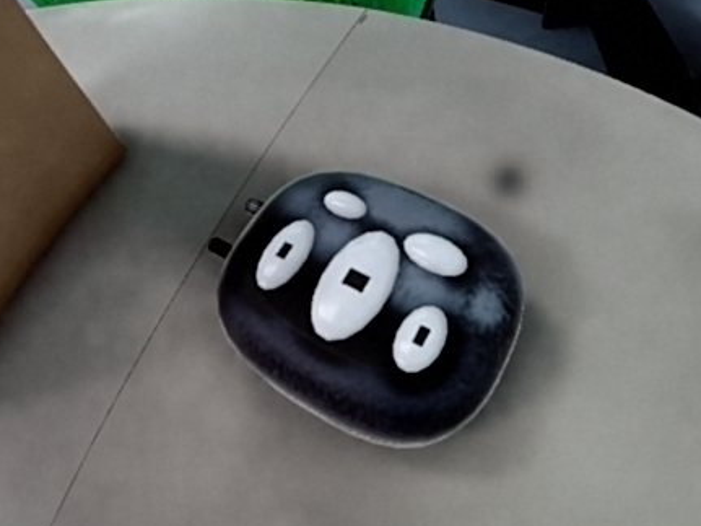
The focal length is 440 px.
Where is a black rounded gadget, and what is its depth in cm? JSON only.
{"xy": [412, 367], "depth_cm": 7.5}
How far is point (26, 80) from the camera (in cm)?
10.9
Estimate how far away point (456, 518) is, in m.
0.09
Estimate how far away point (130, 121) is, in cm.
16.5
